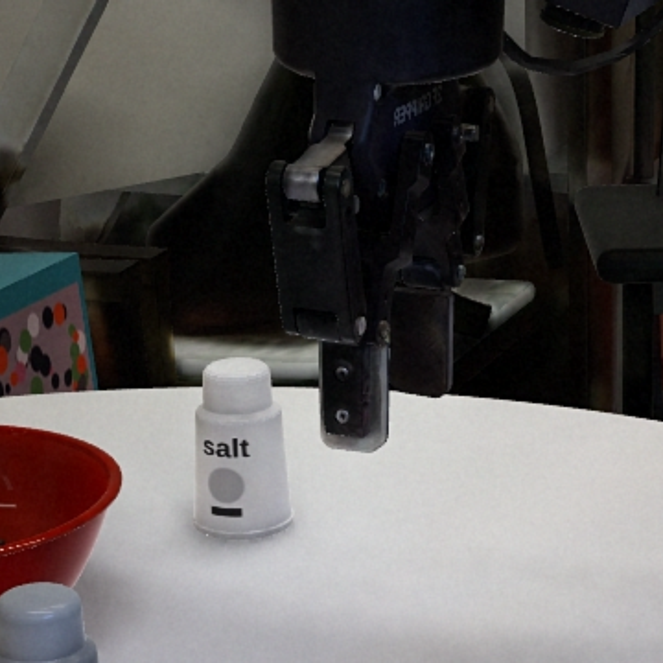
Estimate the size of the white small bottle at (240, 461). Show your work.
Physical size ≈ 5.5 cm
Endpoints: (238, 414), (245, 539)
Apparent size = √((245 - 238)² + (539 - 414)²) = 125 px
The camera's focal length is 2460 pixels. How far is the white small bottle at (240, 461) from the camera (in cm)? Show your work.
Depth = focal length × physical size / apparent size = 2460 × 5.5 / 125 = 108.2 cm
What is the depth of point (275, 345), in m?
2.340
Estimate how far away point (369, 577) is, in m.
1.025
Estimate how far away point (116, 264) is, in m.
2.141
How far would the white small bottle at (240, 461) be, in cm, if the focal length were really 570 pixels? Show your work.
Depth = focal length × physical size / apparent size = 570 × 5.5 / 125 = 25.1 cm
